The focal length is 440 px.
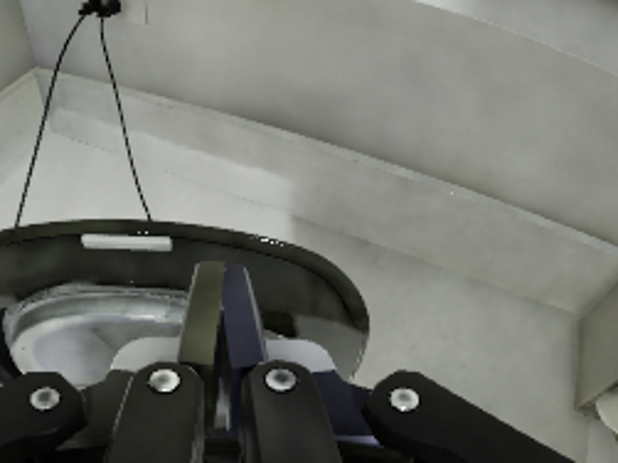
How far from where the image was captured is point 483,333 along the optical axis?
0.643 metres

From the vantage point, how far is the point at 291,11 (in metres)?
0.507

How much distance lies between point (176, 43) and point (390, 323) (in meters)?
0.524

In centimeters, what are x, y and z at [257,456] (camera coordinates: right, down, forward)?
(-0.6, 3.0, 5.4)

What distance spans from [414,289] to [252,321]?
24.72 inches

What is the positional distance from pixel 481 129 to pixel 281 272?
17.95 inches

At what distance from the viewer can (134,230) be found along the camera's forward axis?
0.584 feet

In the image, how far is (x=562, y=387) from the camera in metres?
0.593

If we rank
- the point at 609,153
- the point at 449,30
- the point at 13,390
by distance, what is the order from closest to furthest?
the point at 13,390, the point at 449,30, the point at 609,153

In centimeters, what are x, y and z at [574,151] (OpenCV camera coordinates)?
(36.1, -9.7, 51.3)

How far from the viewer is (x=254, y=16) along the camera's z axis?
525 mm

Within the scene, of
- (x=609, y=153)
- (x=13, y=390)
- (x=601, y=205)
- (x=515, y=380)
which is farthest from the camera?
(x=515, y=380)

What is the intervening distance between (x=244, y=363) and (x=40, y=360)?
8.89 inches

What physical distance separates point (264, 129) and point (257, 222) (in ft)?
0.532

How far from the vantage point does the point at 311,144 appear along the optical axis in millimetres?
636

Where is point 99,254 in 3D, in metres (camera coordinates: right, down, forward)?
(-0.088, 0.011, 0.172)

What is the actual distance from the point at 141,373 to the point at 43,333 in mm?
184

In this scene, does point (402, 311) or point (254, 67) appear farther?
point (402, 311)

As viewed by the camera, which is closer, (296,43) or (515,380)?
(296,43)

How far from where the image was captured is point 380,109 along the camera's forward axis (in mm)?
574

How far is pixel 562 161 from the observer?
53.0 centimetres

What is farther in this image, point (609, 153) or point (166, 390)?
point (609, 153)

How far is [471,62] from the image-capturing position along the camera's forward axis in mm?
484
